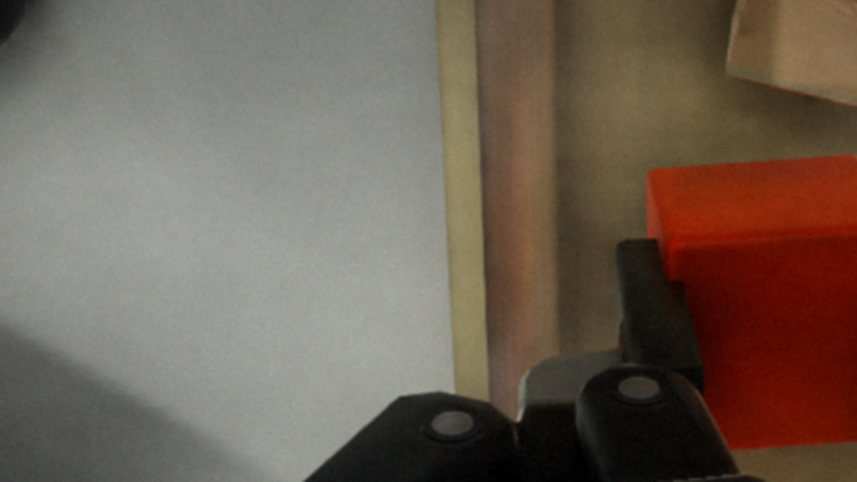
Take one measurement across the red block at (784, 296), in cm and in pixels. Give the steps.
Real span ≈ 3.9 cm
Endpoints: (775, 159), (795, 445)
Apparent span = sqrt((795 - 775)^2 + (445 - 159)^2) = 287 px
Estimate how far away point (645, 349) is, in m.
0.140
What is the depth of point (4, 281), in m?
0.245
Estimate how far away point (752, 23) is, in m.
0.167
